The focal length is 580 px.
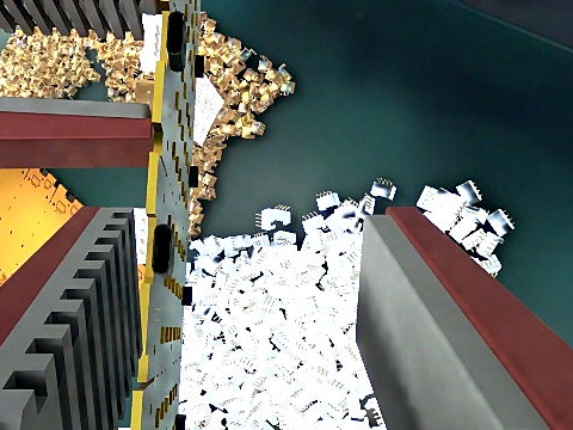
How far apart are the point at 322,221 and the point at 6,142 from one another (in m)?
0.201

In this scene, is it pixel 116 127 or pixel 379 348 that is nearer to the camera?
pixel 379 348

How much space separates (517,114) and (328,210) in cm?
9.9

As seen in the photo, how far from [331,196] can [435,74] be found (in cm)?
7.7

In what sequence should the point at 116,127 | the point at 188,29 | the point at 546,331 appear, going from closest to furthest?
the point at 546,331 < the point at 116,127 < the point at 188,29

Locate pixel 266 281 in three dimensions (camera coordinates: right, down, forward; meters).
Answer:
(-0.010, 0.034, 0.298)

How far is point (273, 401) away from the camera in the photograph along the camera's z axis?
282 millimetres

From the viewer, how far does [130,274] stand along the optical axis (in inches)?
2.63

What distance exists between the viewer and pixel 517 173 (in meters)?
0.257

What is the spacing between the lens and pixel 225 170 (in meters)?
0.341

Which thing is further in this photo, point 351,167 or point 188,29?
point 351,167

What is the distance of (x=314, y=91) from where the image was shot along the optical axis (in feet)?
1.045

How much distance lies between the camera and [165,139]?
4.39 inches

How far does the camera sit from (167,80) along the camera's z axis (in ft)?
0.365

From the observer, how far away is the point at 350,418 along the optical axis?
262 mm

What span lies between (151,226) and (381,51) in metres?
0.229

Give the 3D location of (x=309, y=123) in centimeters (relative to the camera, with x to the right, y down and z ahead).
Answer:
(1.3, -5.0, 31.6)
